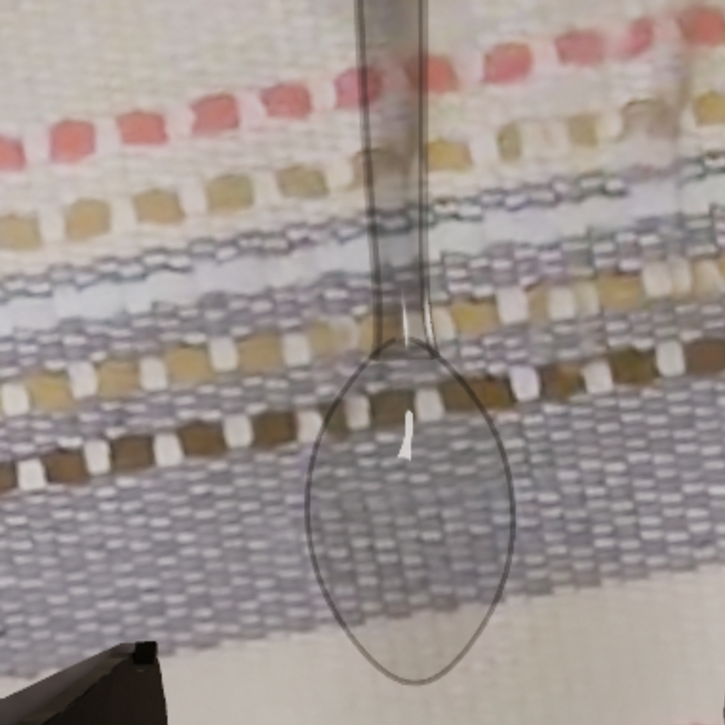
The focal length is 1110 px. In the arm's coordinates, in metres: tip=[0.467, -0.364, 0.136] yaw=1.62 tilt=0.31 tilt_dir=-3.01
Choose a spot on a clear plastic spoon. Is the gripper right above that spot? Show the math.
Clear plastic spoon: pixel (398, 408)
Where the gripper would land: (475, 533)
Gap right in the picture ≈ -0.014 m
Gap up in the picture ≈ 0.024 m
Picture right, in the arm's axes = (cos(yaw), sin(yaw)) = (cos(1.62), sin(1.62)) = (-0.049, 0.999)
Picture up, in the arm's axes = (-sin(yaw), cos(yaw)) = (-0.999, -0.049)
Move = gap right * picture right + gap up * picture up = -0.014 * (-0.049, 0.999) + 0.024 * (-0.999, -0.049) = (-0.023, -0.015) m
New position = tip + move = (0.467, -0.364) + (-0.023, -0.015) = (0.444, -0.379) m
Distance to move = sqrt((-0.023)^2 + (-0.015)^2) = 0.027 m
Lined up (within 0.02 m)? 0.027 >= 0.02, so no
